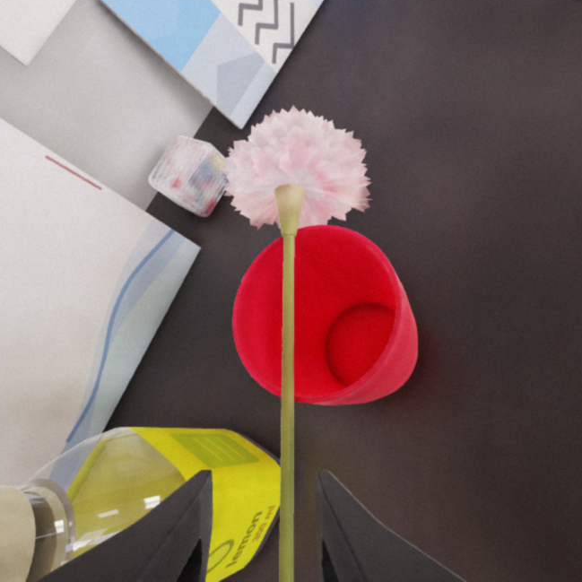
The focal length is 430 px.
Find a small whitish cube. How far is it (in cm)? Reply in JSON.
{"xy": [200, 173], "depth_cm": 31.5}
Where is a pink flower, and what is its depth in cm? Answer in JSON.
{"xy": [296, 186], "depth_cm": 18.7}
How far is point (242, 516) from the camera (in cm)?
18.7
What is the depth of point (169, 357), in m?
0.30
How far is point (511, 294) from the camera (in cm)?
22.6
